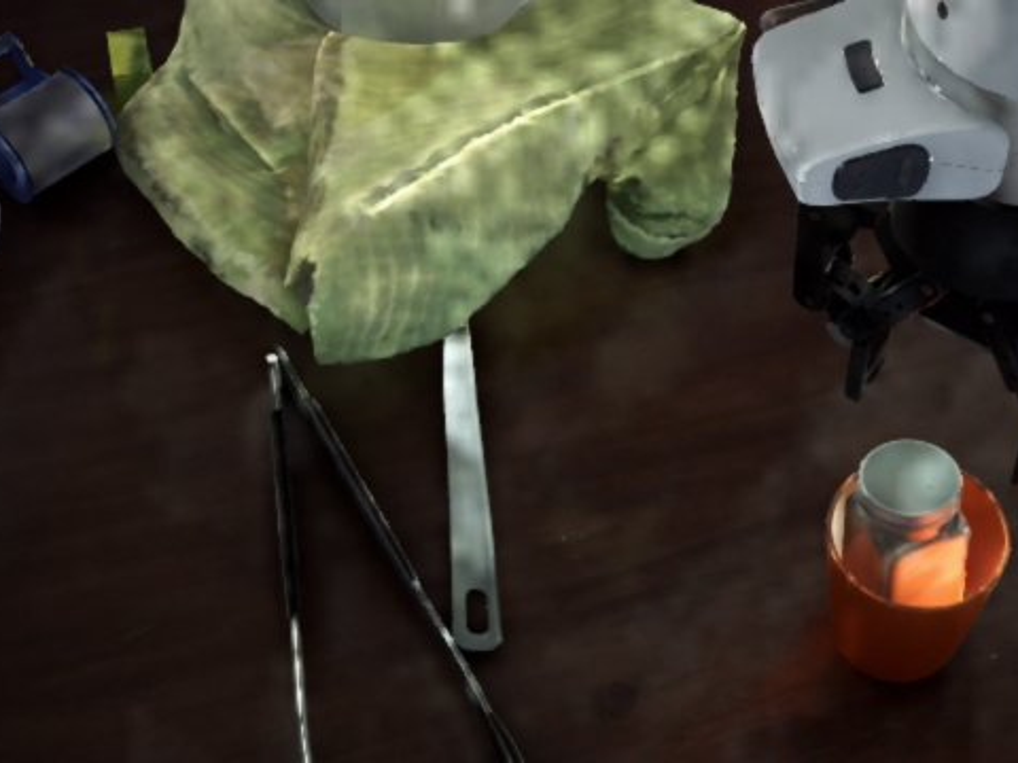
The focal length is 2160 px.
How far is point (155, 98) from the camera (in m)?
1.10
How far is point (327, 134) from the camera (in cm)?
105.2
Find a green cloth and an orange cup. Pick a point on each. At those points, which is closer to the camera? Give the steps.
Green cloth: pixel (387, 176), depth ≈ 102.0 cm
Orange cup: pixel (868, 643), depth ≈ 92.2 cm
Depths: 92.2 < 102.0
Closer to the camera: orange cup
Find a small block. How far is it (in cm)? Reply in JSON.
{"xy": [126, 68], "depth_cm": 111.9}
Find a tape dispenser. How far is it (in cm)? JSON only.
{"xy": [66, 119], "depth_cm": 108.6}
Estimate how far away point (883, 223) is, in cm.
78.5
